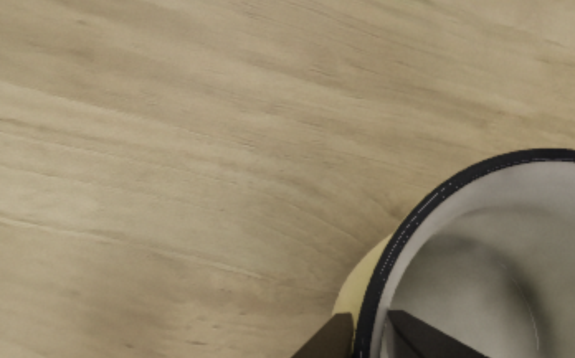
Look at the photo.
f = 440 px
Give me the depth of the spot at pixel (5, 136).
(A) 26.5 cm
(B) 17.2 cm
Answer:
(B)
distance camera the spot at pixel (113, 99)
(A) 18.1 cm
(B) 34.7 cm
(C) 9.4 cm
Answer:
(A)
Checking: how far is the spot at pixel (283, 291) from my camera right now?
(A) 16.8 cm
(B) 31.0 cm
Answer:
(A)
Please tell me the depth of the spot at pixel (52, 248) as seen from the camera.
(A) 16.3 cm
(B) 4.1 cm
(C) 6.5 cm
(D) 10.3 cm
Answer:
(A)
